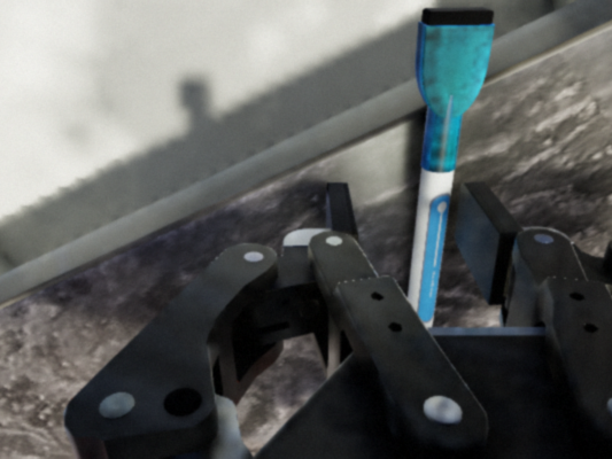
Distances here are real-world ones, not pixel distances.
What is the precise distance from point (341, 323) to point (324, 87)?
0.27 metres

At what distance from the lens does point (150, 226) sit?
188mm

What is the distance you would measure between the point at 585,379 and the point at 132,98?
0.33m

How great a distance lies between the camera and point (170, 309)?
100 mm

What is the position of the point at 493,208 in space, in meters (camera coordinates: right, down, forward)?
(0.051, -0.006, 0.144)

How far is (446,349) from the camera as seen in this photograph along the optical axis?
92mm

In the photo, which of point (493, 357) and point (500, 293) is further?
point (500, 293)

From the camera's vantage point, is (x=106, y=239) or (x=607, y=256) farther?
(x=106, y=239)

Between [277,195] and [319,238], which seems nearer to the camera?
[319,238]

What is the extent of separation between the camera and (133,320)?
198 mm

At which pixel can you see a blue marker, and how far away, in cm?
[447, 129], 15.2 cm

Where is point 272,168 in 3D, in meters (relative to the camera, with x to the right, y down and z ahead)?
(-0.012, -0.021, 0.180)

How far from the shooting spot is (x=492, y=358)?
0.09 meters

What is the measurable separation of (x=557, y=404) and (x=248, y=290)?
5.9 centimetres

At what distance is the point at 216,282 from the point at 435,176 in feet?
0.27

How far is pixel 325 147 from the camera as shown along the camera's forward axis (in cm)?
17.3

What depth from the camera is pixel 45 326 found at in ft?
0.65

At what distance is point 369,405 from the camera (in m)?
0.08
